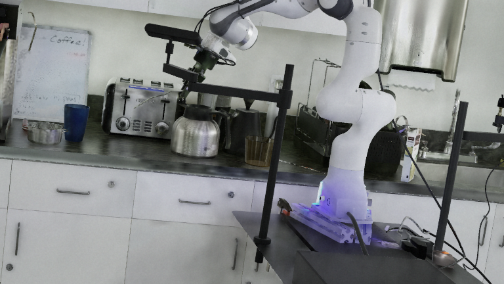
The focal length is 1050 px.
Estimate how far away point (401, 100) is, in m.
4.211
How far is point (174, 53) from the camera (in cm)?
400.5
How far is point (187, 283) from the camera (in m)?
3.562
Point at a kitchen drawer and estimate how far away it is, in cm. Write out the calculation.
Position in the image: (71, 195)
Endpoints: (10, 183), (134, 194)
Apparent size = √((134 - 10)² + (194 - 183)²) = 124 px
True size ≈ 40.1 cm
Depth = focal length × true size / apparent size = 1050 × 40.1 / 124 = 339.6 cm
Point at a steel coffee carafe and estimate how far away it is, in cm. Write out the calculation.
Position in the image: (185, 139)
Endpoints: (172, 128), (230, 135)
Apparent size = √((230 - 172)² + (135 - 128)²) = 58 px
True size ≈ 19.9 cm
Depth = focal length × true size / apparent size = 1050 × 19.9 / 58 = 360.3 cm
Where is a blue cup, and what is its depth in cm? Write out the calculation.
Position in the image: (77, 125)
Endpoints: (64, 122), (87, 122)
Apparent size = 87 - 64 = 23 px
True size ≈ 7.6 cm
Depth = focal length × true size / apparent size = 1050 × 7.6 / 23 = 347.0 cm
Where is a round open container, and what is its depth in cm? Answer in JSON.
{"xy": [37, 131], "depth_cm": 341.8}
